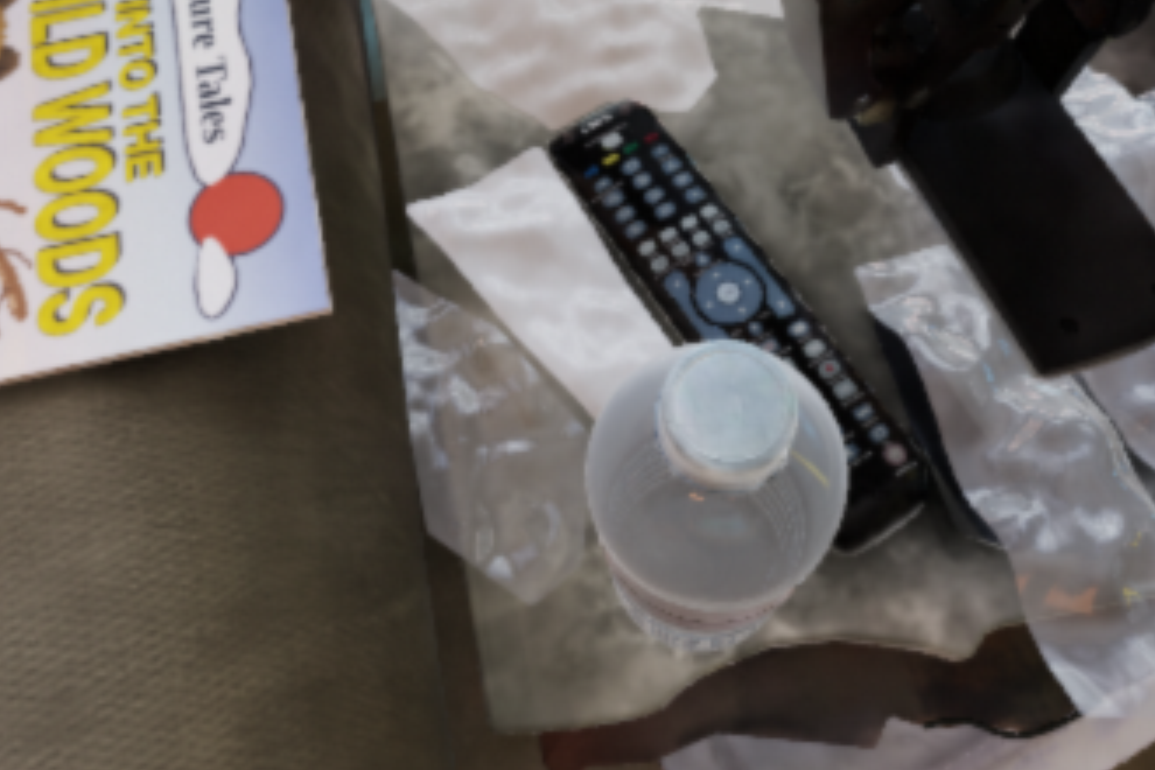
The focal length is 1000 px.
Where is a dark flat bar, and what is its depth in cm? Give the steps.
Pixel: (1093, 260)
Opposite edges: (966, 274), (1110, 168)
Size in pixels = √((1110 - 966)² + (274 - 168)²) = 179 px
Actual size ≈ 5.1 cm
Depth = focal length · actual size / size in pixels = 1000 · 5.1 / 179 = 28.5 cm
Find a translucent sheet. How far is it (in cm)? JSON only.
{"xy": [526, 26], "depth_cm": 45.8}
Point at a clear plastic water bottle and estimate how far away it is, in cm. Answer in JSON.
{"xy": [687, 551], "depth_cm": 21.0}
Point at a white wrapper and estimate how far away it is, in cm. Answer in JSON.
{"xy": [505, 239], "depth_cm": 39.6}
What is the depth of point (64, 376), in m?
0.261
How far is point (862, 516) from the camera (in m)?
0.352
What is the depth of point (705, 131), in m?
0.450
